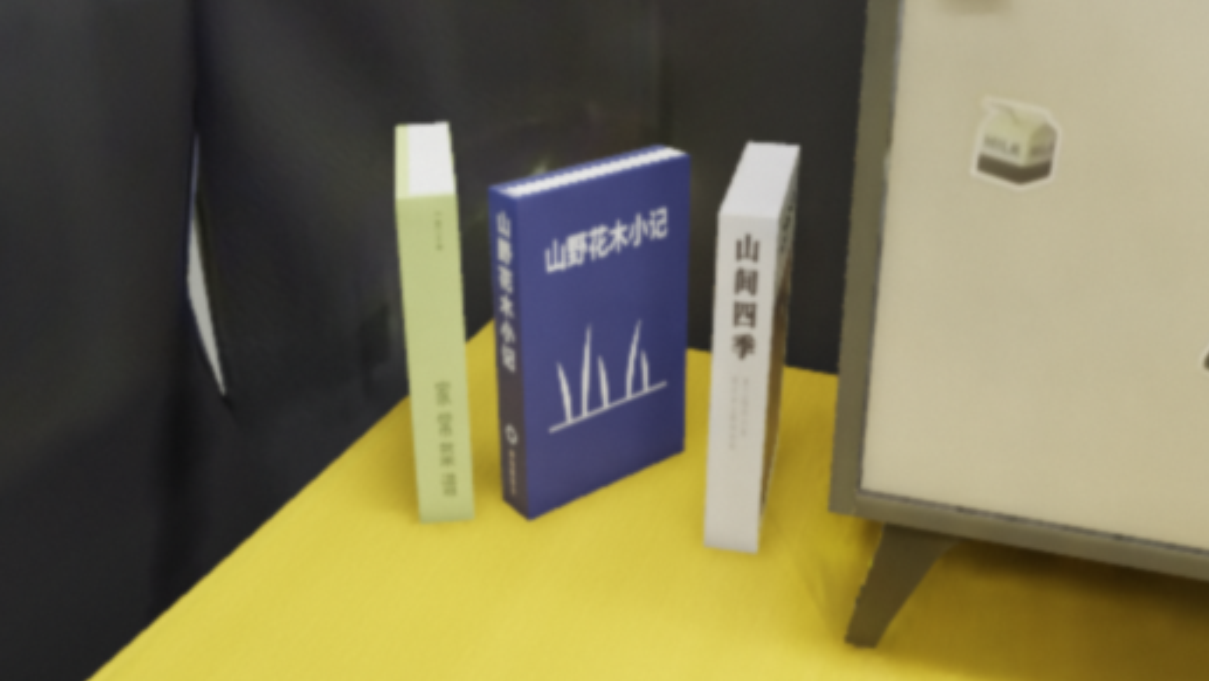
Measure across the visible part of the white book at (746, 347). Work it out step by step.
Actual size ≈ 29.1 cm
Opposite edges: (732, 549), (762, 142)
Size in the image = √((762 - 732)² + (549 - 142)²) = 408 px
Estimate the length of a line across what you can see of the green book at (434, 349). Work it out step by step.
Actual size ≈ 29.7 cm
Opposite edges: (421, 124), (444, 521)
Size in the image = √((444 - 421)² + (521 - 124)²) = 398 px
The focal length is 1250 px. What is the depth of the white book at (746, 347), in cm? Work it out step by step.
Distance = focal length × actual size / size in the image = 1250 × 29.1 / 408 = 89.2 cm
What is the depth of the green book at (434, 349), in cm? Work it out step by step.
Distance = focal length × actual size / size in the image = 1250 × 29.7 / 398 = 93.3 cm
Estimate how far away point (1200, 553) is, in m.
0.68
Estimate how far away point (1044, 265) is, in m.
0.65
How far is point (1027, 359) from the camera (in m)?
0.67
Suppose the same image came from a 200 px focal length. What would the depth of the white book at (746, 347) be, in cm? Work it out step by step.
Distance = focal length × actual size / size in the image = 200 × 29.1 / 408 = 14.3 cm
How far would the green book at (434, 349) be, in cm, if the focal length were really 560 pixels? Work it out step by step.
Distance = focal length × actual size / size in the image = 560 × 29.7 / 398 = 41.8 cm
